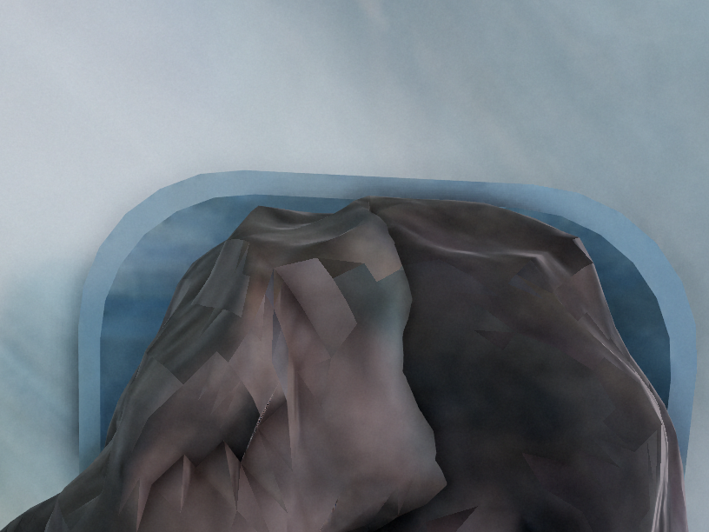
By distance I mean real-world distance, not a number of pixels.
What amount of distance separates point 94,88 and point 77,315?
42 mm

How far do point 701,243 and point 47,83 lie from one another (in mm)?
129

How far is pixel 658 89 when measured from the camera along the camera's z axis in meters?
0.17

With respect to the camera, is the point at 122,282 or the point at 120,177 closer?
the point at 122,282

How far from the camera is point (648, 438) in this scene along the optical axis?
0.07m

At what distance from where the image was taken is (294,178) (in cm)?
10.2

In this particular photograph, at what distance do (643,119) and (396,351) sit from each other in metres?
0.12

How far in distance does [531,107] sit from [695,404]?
0.07 m

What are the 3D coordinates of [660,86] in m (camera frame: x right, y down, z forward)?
(0.064, -0.038, 0.170)

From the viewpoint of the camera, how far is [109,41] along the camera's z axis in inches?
5.84

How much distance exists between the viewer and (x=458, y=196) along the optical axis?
101mm

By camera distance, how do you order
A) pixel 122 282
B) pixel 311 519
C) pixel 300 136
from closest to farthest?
pixel 311 519
pixel 122 282
pixel 300 136

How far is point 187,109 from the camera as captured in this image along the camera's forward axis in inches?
6.02

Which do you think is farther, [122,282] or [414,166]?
[414,166]

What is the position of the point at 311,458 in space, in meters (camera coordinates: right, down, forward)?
(-0.004, 0.016, 0.069)

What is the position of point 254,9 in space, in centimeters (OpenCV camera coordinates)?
(-2.1, -5.3, 16.5)

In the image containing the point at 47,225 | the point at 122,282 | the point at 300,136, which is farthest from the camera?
the point at 300,136

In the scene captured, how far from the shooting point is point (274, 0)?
0.549ft

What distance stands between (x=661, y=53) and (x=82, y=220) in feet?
0.40

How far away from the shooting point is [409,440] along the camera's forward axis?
0.07m

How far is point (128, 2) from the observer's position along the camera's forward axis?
0.499ft

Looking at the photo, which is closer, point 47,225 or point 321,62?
point 47,225

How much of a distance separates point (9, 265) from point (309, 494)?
81mm
